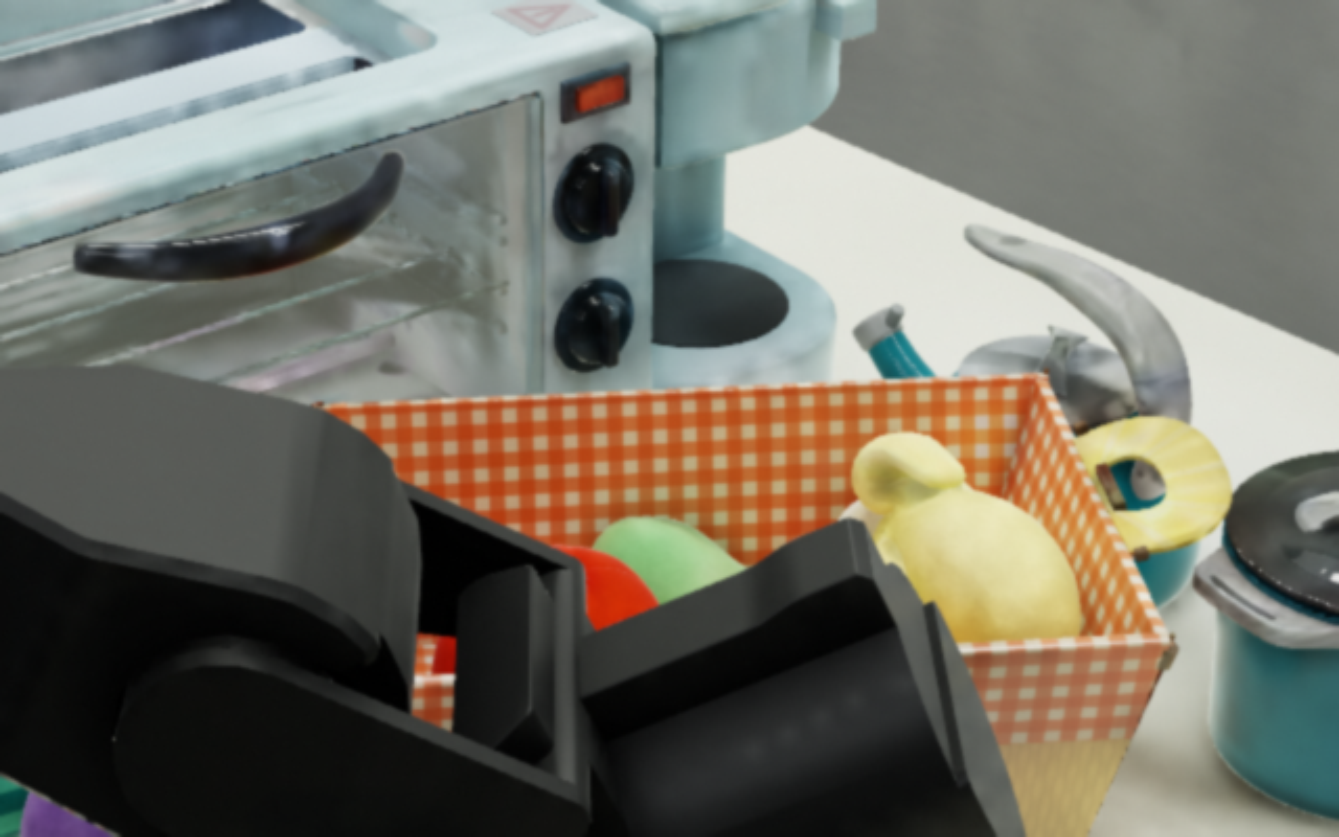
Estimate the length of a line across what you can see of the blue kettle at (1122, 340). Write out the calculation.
Real size ~ 8.8 cm
Edge pixels: (1031, 240), (1192, 416)
Size in pixels = sqrt((1192 - 1031)**2 + (416 - 240)**2) = 239 px
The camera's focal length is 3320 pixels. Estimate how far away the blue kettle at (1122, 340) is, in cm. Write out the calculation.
Distance from the camera = focal length * real size / size in pixels = 3320 * 8.8 / 239 = 122.2 cm
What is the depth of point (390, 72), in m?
1.15
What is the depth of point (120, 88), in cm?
118.2
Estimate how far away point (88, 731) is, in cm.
52.2
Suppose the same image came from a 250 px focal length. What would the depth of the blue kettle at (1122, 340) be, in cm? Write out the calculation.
Distance from the camera = focal length * real size / size in pixels = 250 * 8.8 / 239 = 9.2 cm
